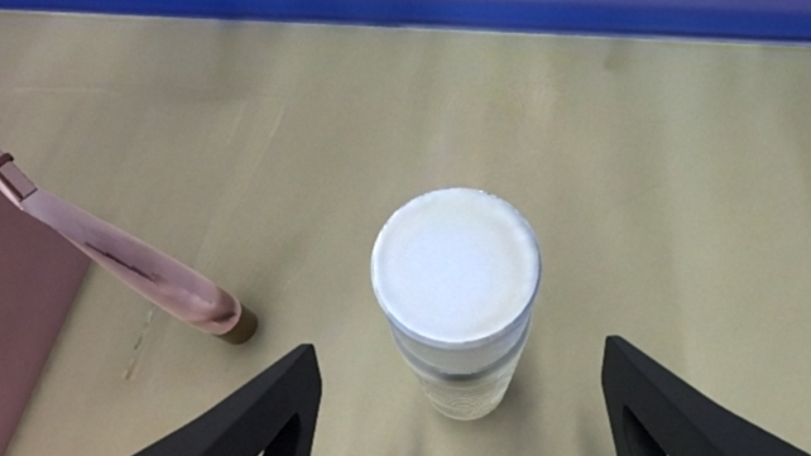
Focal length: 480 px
I need to line up with the pink cosmetic tube at [157, 282]. How far sideways? In centimeters, please. Round it. Tell me briefly.
Close to 10 centimeters left.
From the wrist cam's point of view, where is the point at [24, 382] relative to the gripper's aim, horizontally and vertically? In centimeters, please. Round it. Answer in a sentence.
Slide 20 centimeters left and 9 centimeters down.
Homework: given the wrist camera view, must the robot's hand move up or down to point directly at the point at [18, 196]? Tell me briefly.
Up, in the camera frame.
Would moving the gripper 2.1 centimeters in its pointing direction leave it still before the pink cosmetic tube at [157, 282]? Answer yes or no.
Yes
Could you tell me how far to the left or right the point at [18, 196] is from the fingers? In centimeters, please. Round it. Tell me briefly.
Something like 10 centimeters left.
Would the gripper still be short of the point at [15, 217] after advancing 5 centimeters in the direction it points? Answer yes or no.
Yes
